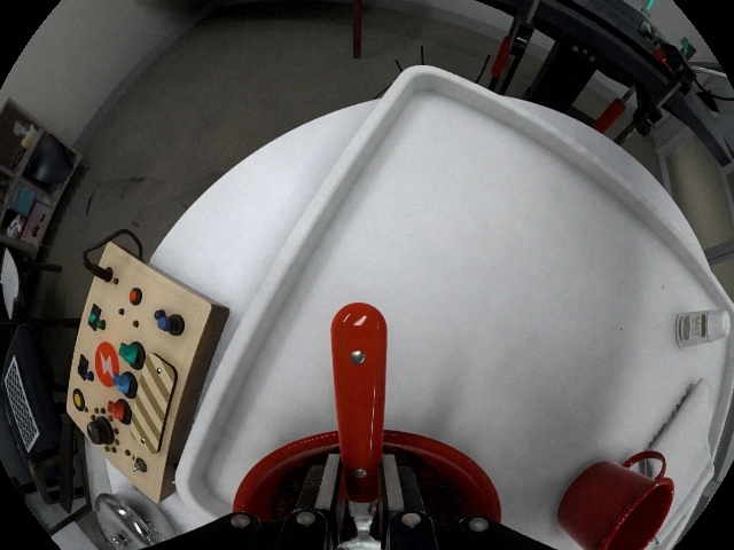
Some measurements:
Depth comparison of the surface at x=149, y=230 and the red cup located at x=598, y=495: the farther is the surface at x=149, y=230.
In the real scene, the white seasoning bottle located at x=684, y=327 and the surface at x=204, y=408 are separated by 472 mm, point to point.
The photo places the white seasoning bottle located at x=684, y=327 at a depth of 171 mm.
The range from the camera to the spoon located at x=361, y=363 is 86 mm.
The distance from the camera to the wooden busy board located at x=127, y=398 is 157 mm.
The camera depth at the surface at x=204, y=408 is 156 mm.
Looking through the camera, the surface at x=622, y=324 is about 189 mm away.
